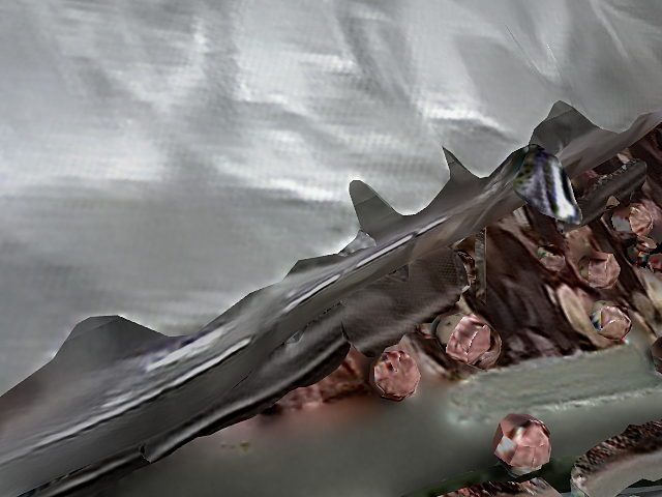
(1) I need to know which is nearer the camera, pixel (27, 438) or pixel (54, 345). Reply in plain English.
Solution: Of the two, pixel (27, 438) and pixel (54, 345), the one nearest the camera is pixel (54, 345).
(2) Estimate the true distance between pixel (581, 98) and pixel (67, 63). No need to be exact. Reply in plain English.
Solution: The segment joining pixel (581, 98) and pixel (67, 63) has a length of 4 inches.
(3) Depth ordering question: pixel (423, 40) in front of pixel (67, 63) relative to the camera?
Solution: No
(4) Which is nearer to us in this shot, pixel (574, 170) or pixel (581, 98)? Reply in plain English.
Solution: Of pixel (574, 170) and pixel (581, 98), the camera is closer to pixel (581, 98).
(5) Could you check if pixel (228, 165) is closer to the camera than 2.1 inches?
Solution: No
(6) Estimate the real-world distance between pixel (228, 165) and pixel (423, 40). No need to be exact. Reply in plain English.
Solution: The straight-line distance between pixel (228, 165) and pixel (423, 40) is 2 inches.
